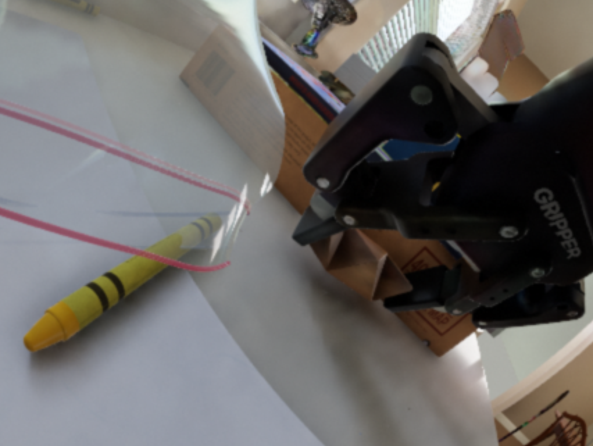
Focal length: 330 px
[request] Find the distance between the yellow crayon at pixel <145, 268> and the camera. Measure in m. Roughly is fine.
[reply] Approximately 0.08 m
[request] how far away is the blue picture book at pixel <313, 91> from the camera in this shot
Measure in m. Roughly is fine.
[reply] Approximately 0.20 m
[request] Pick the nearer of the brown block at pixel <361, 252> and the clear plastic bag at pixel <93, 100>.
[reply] The clear plastic bag
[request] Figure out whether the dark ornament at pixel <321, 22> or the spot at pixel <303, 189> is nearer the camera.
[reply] The spot at pixel <303, 189>
